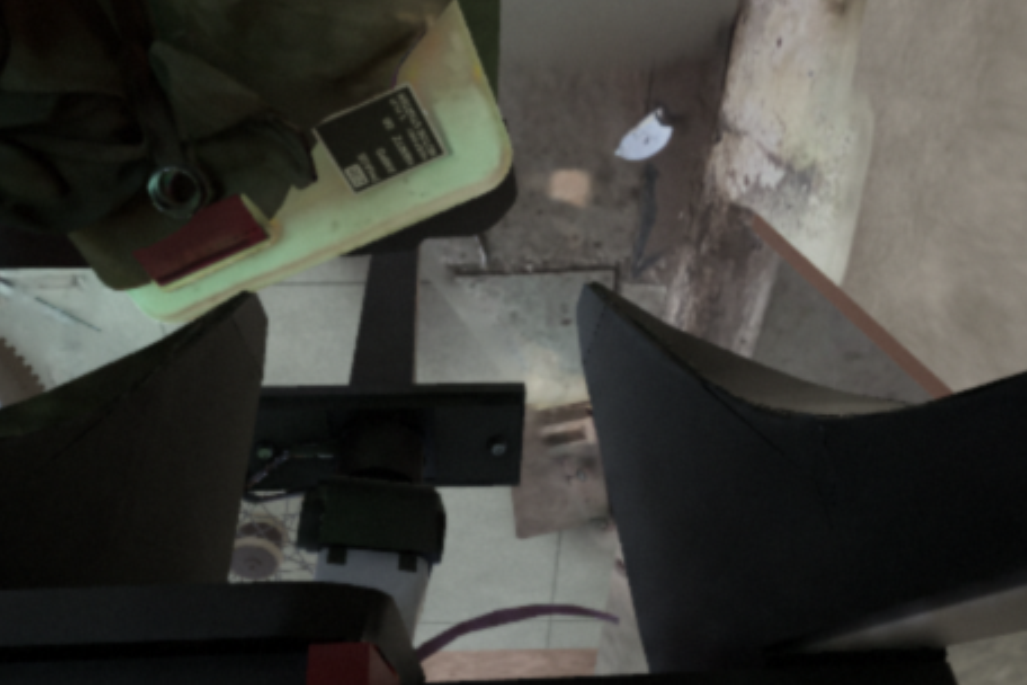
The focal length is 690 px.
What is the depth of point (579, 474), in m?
1.682
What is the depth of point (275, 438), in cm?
51.7
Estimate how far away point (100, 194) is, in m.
0.310
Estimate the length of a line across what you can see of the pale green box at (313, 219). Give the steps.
True size ≈ 20.4 cm
Edge pixels: (180, 324), (488, 82)
Size in pixels = √((488 - 180)² + (324 - 82)²) = 392 px
